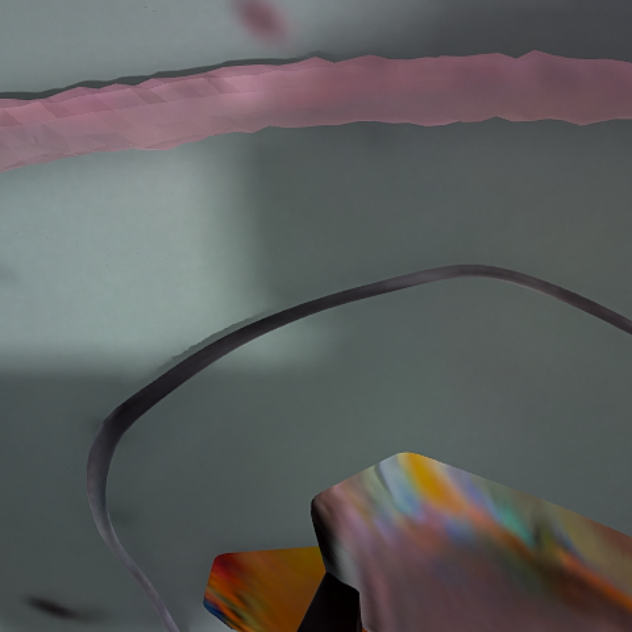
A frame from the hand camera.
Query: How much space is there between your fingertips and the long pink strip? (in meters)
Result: 0.062 m
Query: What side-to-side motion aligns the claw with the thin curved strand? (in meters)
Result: left by 0.063 m
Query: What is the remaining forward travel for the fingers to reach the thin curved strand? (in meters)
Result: 0.027 m
